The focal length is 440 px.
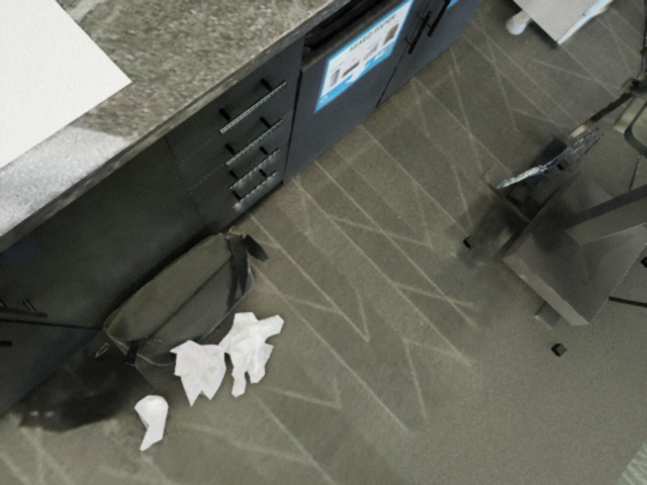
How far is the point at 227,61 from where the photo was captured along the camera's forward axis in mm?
667

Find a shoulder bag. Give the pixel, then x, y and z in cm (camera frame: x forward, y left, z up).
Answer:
[196, 303], at (125.8, 36.4, -17.5)

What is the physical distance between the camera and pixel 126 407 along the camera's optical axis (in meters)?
1.319

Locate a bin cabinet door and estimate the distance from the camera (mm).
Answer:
(357, 87), 1244 mm

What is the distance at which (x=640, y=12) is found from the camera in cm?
195.5

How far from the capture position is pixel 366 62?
1.115 meters

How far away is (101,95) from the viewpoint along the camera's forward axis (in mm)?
624

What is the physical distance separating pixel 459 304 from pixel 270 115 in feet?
3.159

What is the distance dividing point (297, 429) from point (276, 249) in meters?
0.580

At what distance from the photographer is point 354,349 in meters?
1.447

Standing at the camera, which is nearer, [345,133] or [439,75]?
[345,133]

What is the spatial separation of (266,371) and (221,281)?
337 millimetres

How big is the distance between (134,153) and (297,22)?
326 mm

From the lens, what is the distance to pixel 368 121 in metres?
1.649

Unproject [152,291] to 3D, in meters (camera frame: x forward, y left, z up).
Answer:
(1.145, 0.447, -0.128)

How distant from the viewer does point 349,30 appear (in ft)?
3.019

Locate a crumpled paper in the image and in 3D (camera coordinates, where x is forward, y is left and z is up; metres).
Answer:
(152,409), at (1.280, 0.500, -0.488)

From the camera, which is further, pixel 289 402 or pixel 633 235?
pixel 633 235

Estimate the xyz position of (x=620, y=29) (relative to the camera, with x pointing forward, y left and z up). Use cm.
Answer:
(191.7, -129.5, 92.9)

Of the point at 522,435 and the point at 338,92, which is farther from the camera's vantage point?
the point at 522,435
